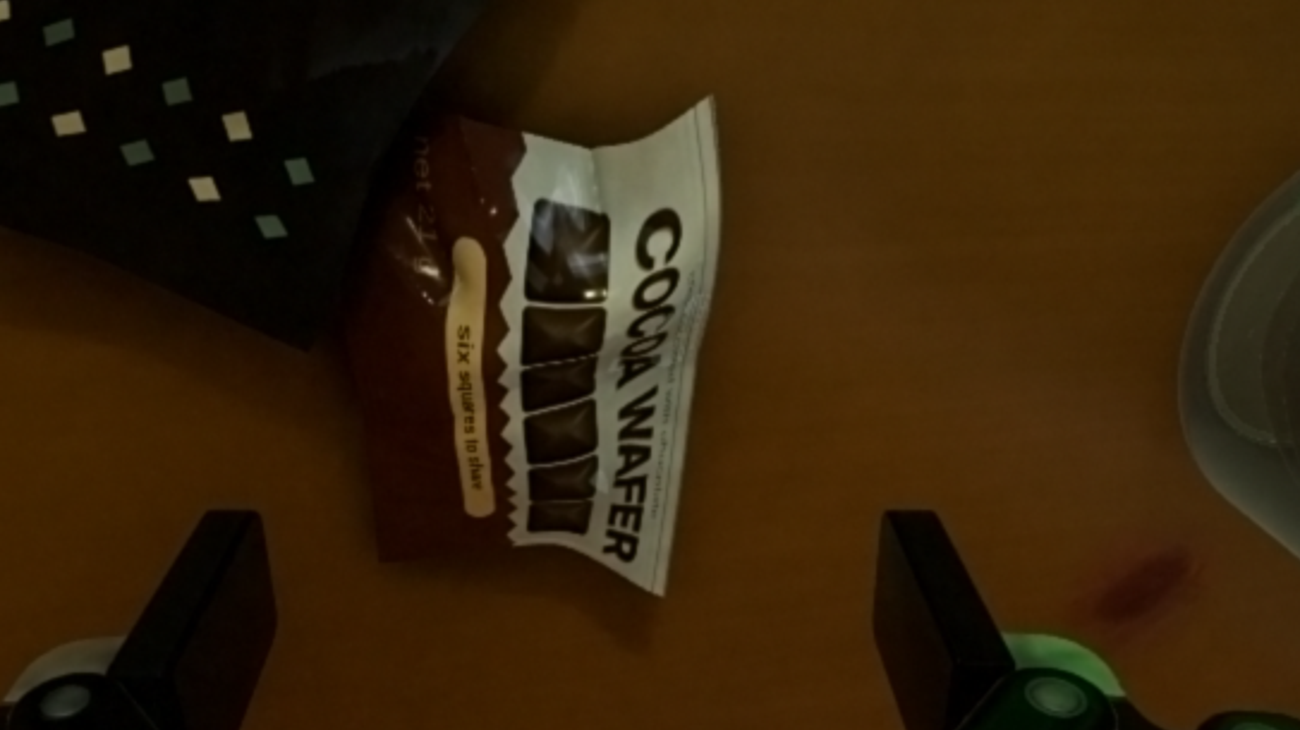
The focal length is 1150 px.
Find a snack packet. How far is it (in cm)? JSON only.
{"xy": [563, 408], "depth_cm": 21.4}
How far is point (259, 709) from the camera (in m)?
0.27
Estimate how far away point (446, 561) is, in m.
0.27
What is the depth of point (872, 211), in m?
0.26
